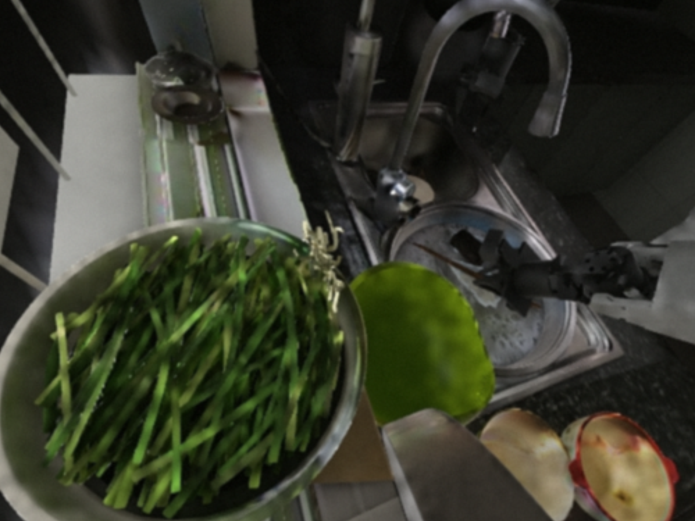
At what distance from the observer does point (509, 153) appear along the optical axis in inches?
29.40

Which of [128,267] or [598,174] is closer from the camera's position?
[128,267]

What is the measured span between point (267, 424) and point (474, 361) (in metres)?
0.29

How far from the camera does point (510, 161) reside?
730mm

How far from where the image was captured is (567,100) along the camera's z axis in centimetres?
117.6

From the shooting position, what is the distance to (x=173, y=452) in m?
0.18

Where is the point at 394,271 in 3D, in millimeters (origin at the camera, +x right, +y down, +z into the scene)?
(65, 18, 416)

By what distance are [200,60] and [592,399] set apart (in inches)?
28.95

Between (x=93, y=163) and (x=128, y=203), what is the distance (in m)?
0.07

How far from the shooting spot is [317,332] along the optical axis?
226 millimetres

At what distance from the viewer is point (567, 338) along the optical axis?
1.562 feet

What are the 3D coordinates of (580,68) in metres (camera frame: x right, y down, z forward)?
(0.809, -0.653, 1.070)

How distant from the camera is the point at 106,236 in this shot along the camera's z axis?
34.0cm

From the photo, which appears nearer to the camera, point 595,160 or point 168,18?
point 168,18

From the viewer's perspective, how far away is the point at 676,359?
0.49 metres

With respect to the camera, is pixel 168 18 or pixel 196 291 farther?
pixel 168 18

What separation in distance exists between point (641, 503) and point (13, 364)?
61.8cm
